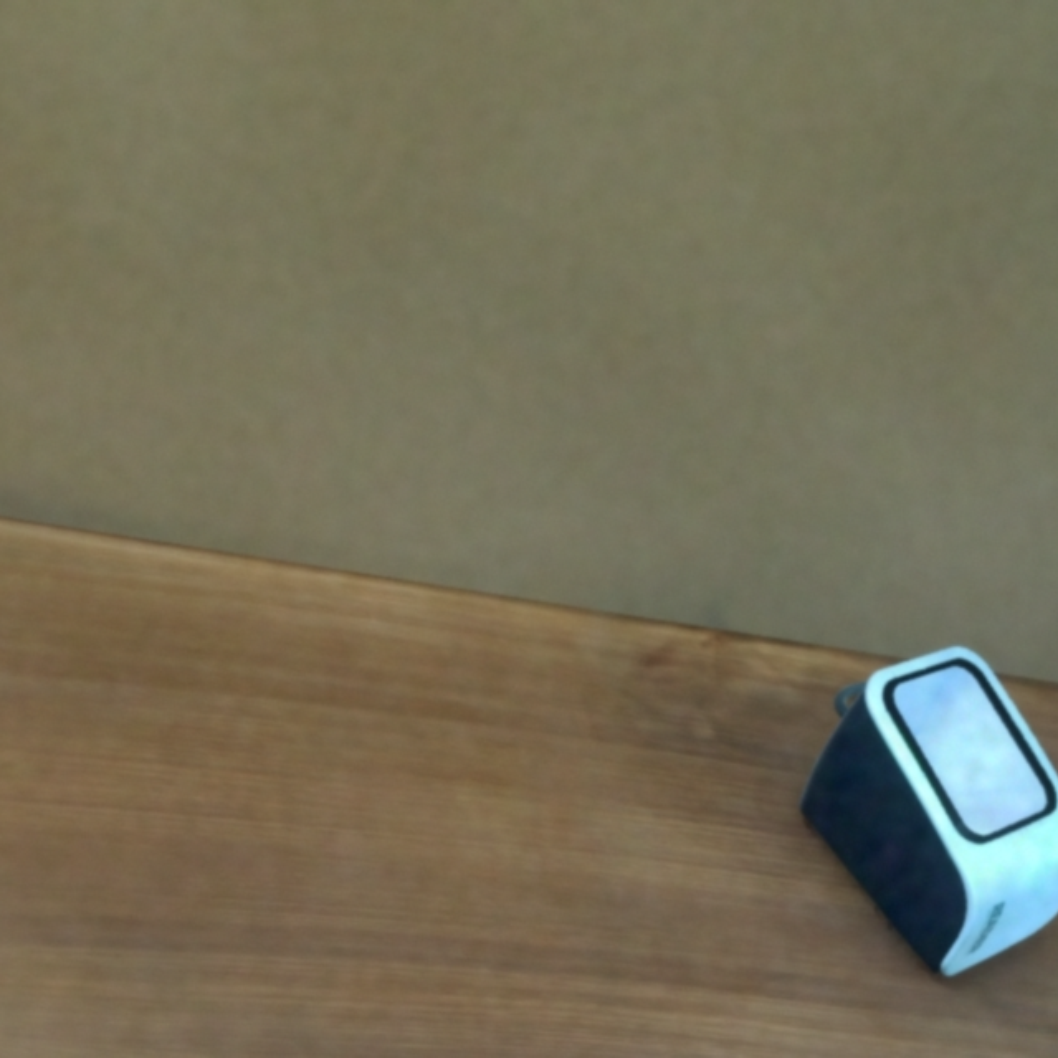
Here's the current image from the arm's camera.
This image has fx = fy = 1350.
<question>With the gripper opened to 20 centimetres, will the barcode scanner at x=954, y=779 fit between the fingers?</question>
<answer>yep</answer>
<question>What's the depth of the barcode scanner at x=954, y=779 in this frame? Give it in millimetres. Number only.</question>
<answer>636</answer>
